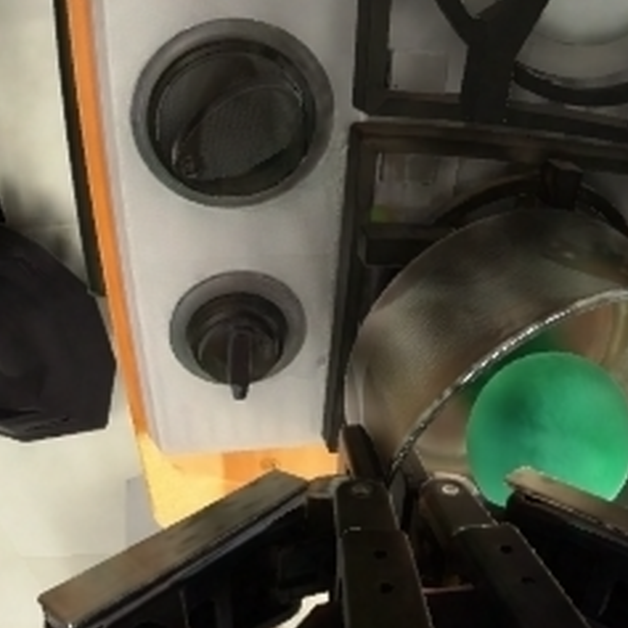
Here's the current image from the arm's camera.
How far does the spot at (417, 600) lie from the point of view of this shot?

7.7 centimeters

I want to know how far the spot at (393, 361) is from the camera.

15.0 centimeters

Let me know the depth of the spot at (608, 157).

18.3 centimeters

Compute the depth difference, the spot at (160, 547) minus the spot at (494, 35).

-6.0 centimeters

